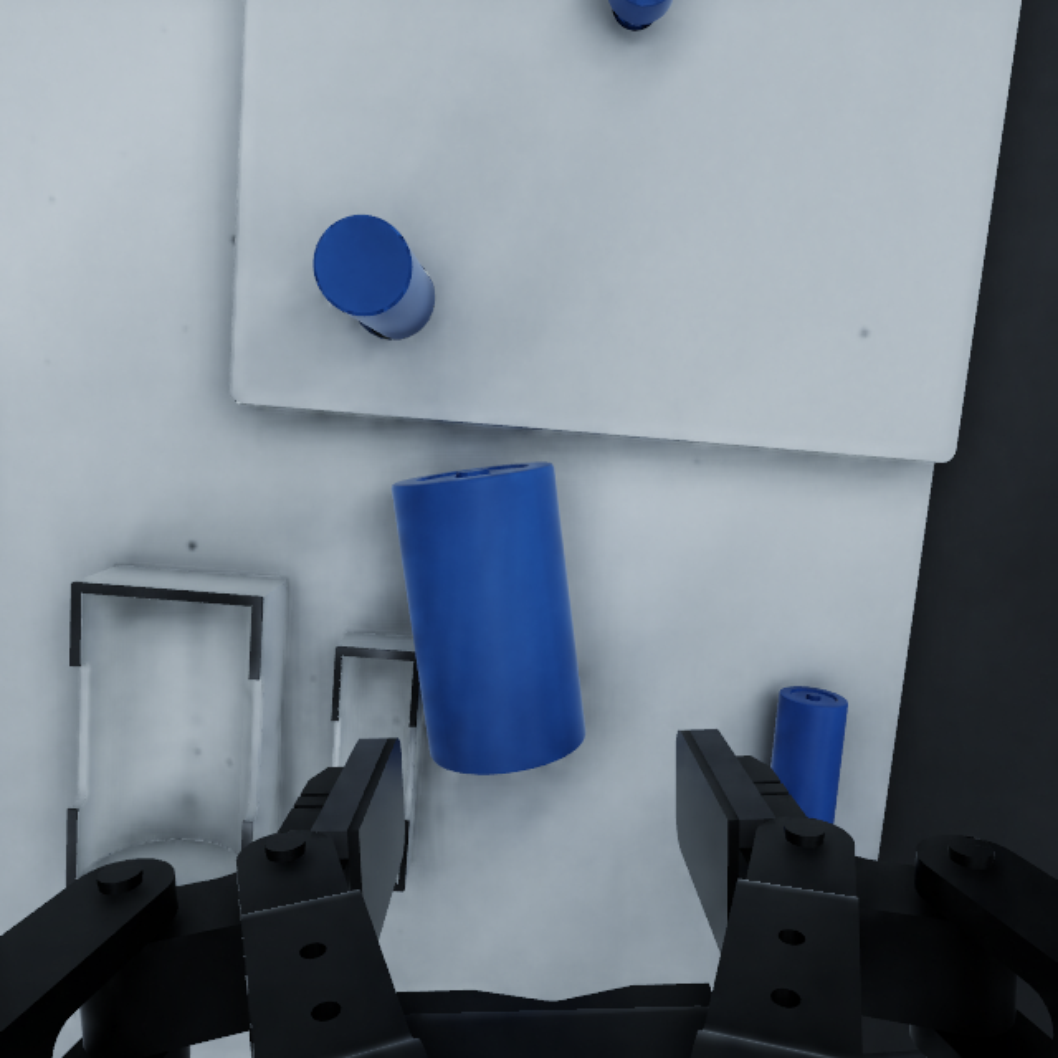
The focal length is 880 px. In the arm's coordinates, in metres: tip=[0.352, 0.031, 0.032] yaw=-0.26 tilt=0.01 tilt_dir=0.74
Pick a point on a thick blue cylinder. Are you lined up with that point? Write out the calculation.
Thick blue cylinder: at (465, 544)
Where the gripper would land: (537, 754)
Gap right in the image ≈ -0.013 m
Gap up in the image ≈ 0.041 m
Image right, in the arm's axes = (cos(yaw), sin(yaw)) = (cos(-0.26), sin(-0.26)) = (0.966, -0.257)
Image up, in the arm's axes = (-sin(yaw), cos(yaw)) = (0.257, 0.966)
Move = gap right × image right + gap up × image up = -0.013 × (0.966, -0.257) + 0.041 × (0.257, 0.966) = (-0.002, 0.043) m
Target = tip + move = (0.352, 0.031) + (-0.002, 0.043) = (0.350, 0.074) m
Distance to move = √((-0.002)² + 0.043²) = 0.043 m
Lined up (within 0.02 m)? 0.043 ≥ 0.02, so no
